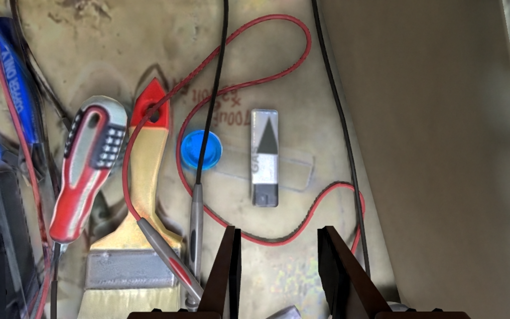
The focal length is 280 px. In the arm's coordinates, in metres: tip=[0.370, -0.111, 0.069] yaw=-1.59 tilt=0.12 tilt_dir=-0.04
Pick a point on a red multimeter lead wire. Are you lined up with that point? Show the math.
Red multimeter lead wire: at (153, 108)
Spot straight below the gripper: (270, 204)
Error right in the picture: about -0.087 m
Error up in the picture: about 0.074 m
Picture right, in the arm's axes = (cos(yaw), sin(yaw)) = (cos(-1.59), sin(-1.59)) = (-0.019, -1.000)
Picture up, in the arm's axes = (-sin(yaw), cos(yaw)) = (1.000, -0.019)
Move = error right * picture right + error up * picture up = -0.087 * (-0.019, -1.000) + 0.074 * (1.000, -0.019) = (0.076, 0.086) m
Target = tip + move = (0.370, -0.111) + (0.076, 0.086) = (0.446, -0.025) m
Length of the move = sqrt(0.076^2 + 0.086^2) = 0.115 m
Lined up (within 0.02 m)? 0.115 >= 0.02, so no
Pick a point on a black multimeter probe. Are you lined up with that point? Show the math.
Black multimeter probe: at (194, 269)
Spot straight below the gripper: (270, 204)
Error right in the picture: about -0.062 m
Error up in the picture: about -0.055 m
Picture right, in the arm's axes = (cos(yaw), sin(yaw)) = (cos(-1.59), sin(-1.59)) = (-0.019, -1.000)
Picture up, in the arm's axes = (-sin(yaw), cos(yaw)) = (1.000, -0.019)
Move = error right * picture right + error up * picture up = -0.062 * (-0.019, -1.000) + (-0.055) * (1.000, -0.019) = (-0.054, 0.063) m
Target = tip + move = (0.370, -0.111) + (-0.054, 0.063) = (0.316, -0.048) m
Length of the move = sqrt((-0.054)^2 + 0.063^2) = 0.083 m
Lined up (within 0.02 m)? 0.083 >= 0.02, so no
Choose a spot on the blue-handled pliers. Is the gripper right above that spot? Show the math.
Blue-handled pliers: at (34, 134)
Spot straight below the gripper: (270, 204)
Error right in the picture: about -0.181 m
Error up in the picture: about 0.055 m
Picture right, in the arm's axes = (cos(yaw), sin(yaw)) = (cos(-1.59), sin(-1.59)) = (-0.019, -1.000)
Picture up, in the arm's axes = (-sin(yaw), cos(yaw)) = (1.000, -0.019)
Move = error right * picture right + error up * picture up = -0.181 * (-0.019, -1.000) + 0.055 * (1.000, -0.019) = (0.058, 0.180) m
Target = tip + move = (0.370, -0.111) + (0.058, 0.180) = (0.428, 0.069) m
Length of the move = sqrt(0.058^2 + 0.180^2) = 0.189 m
Lined up (within 0.02 m)? 0.189 >= 0.02, so no
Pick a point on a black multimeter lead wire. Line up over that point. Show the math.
Black multimeter lead wire: at (316, 18)
Spot straight below the gripper: (270, 204)
Error right in the picture: about 0.032 m
Error up in the picture: about 0.141 m
Picture right, in the arm's axes = (cos(yaw), sin(yaw)) = (cos(-1.59), sin(-1.59)) = (-0.019, -1.000)
Picture up, in the arm's axes = (-sin(yaw), cos(yaw)) = (1.000, -0.019)
Move = error right * picture right + error up * picture up = 0.032 * (-0.019, -1.000) + 0.141 * (1.000, -0.019) = (0.140, -0.035) m
Target = tip + move = (0.370, -0.111) + (0.140, -0.035) = (0.510, -0.146) m
Length of the move = sqrt(0.140^2 + (-0.035)^2) = 0.144 m
Lined up to begin with (within 0.02 m)? 0.144 >= 0.02, so no
